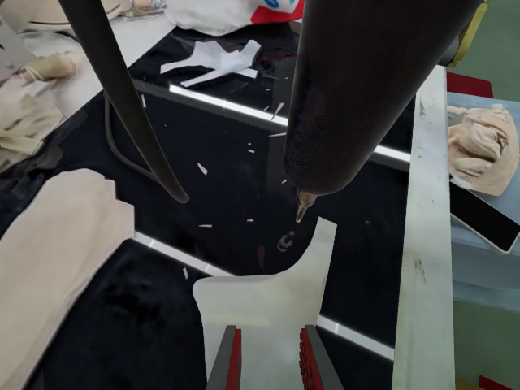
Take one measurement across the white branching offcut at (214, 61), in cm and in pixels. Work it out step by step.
True size: about 14.7 cm
Edge pixels: (160, 70), (258, 55)
Apparent size = sqrt((258 - 160)^2 + (70 - 55)^2) = 99 px
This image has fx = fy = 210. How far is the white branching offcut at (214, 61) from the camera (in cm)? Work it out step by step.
Depth = focal length * true size / apparent size = 210 * 14.7 / 99 = 31.2 cm
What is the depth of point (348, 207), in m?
0.216
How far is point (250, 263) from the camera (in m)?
0.188
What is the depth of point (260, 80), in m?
0.310
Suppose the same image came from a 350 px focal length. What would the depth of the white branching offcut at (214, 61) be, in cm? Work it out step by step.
Depth = focal length * true size / apparent size = 350 * 14.7 / 99 = 52.0 cm
